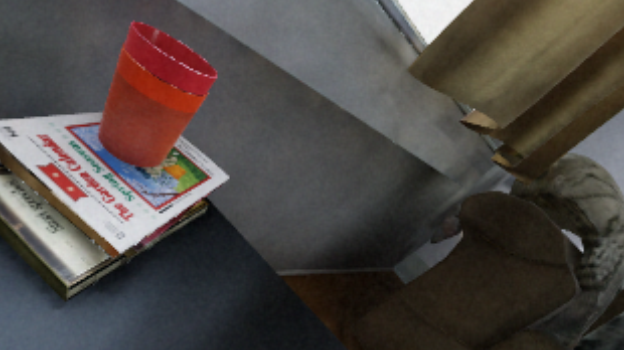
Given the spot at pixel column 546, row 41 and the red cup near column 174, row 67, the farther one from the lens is the spot at pixel column 546, row 41.
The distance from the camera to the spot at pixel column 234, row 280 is 10.8 in.
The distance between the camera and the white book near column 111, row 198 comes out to 7.4 in.
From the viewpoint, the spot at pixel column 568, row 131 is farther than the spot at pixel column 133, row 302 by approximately 31.4 in.
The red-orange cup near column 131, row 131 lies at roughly 8.4 in from the camera.
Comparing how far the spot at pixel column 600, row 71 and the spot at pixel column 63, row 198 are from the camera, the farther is the spot at pixel column 600, row 71.
